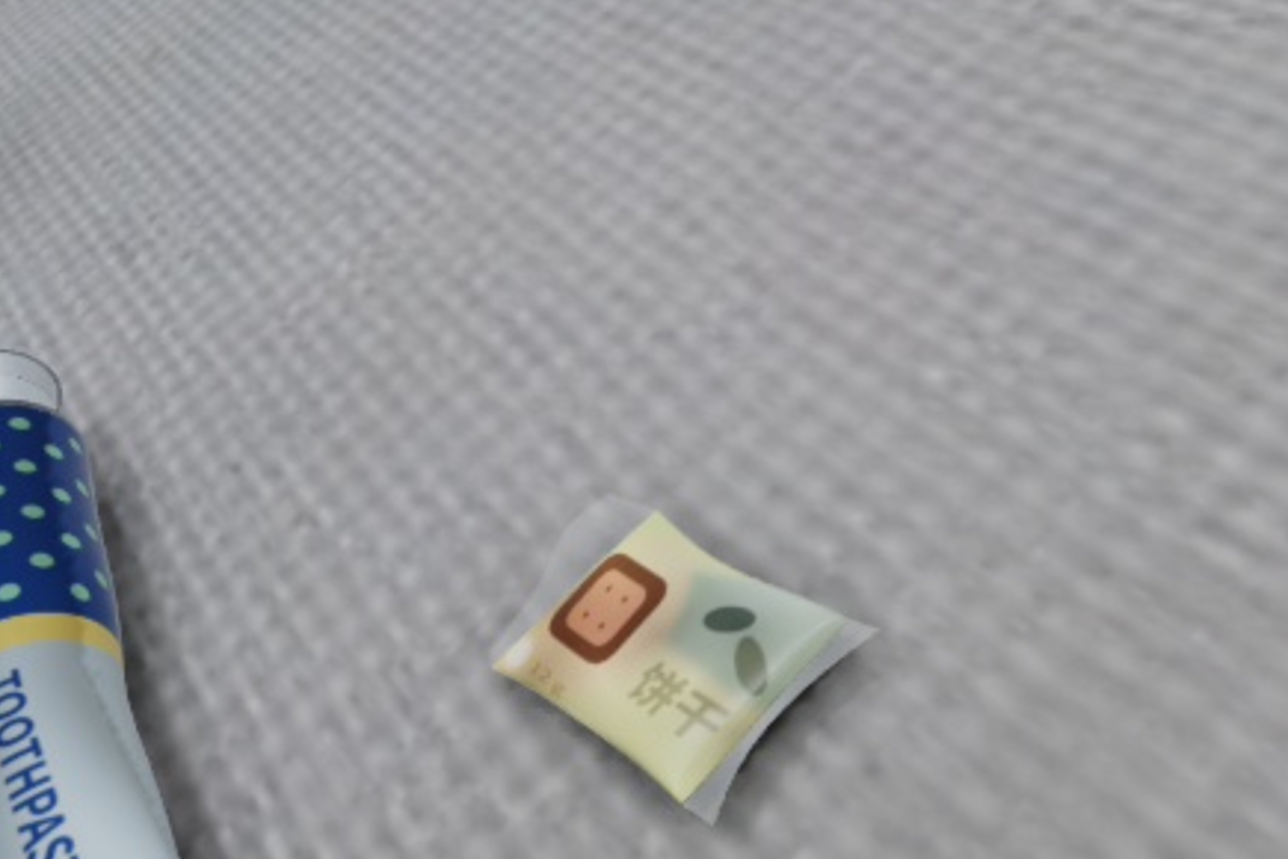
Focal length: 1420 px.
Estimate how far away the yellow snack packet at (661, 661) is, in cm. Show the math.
Actual size ≈ 3.8 cm
Edges: (605, 740), (731, 567)
Size in the image = sqrt((731 - 605)^2 + (740 - 567)^2) = 214 px
Distance = focal length * actual size / size in the image = 1420 * 3.8 / 214 = 25.2 cm
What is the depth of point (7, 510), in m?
0.31
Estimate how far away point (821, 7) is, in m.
0.37
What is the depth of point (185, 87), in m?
0.50
